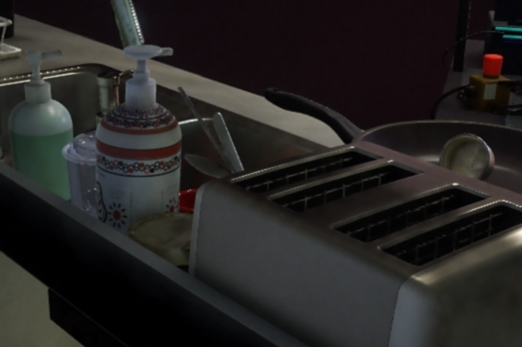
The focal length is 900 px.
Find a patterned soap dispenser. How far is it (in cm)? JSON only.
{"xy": [134, 179], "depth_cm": 88.7}
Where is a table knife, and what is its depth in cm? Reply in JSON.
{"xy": [231, 155], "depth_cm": 92.0}
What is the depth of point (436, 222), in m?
0.675
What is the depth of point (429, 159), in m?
1.333
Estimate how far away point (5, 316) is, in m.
2.062
